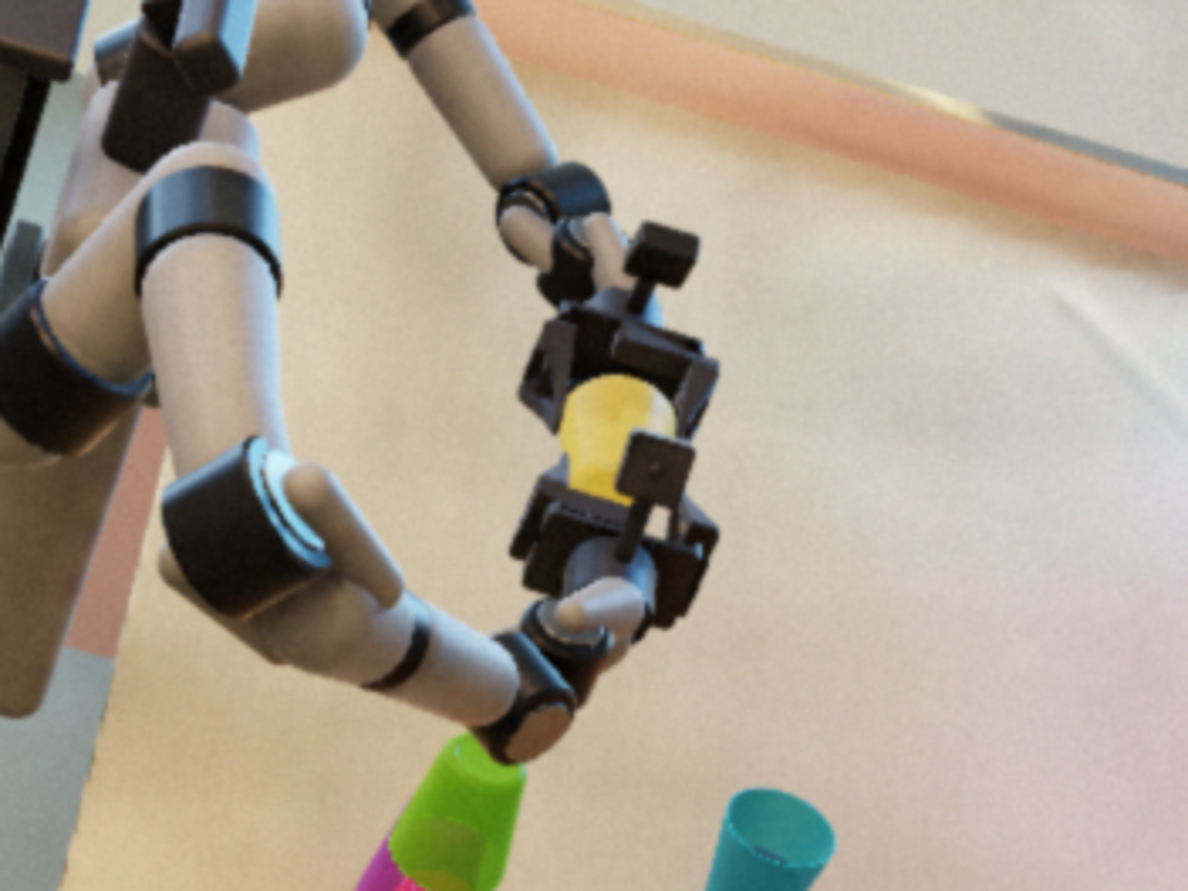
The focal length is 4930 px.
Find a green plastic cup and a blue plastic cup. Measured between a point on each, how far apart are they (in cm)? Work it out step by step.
Green plastic cup: at (464, 828), depth ≈ 308.7 cm
Blue plastic cup: at (771, 825), depth ≈ 331.2 cm
Difference across the image ≈ 21.3 cm
Depth difference = 331.2 − 308.7 = 22.5 cm
Straight-line distance = √(difference across the image² + depth difference²) = √(21.3² + 22.5²) = 31.0 cm
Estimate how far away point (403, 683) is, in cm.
285.8
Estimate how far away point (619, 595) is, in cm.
304.4
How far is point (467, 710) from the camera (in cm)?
291.8
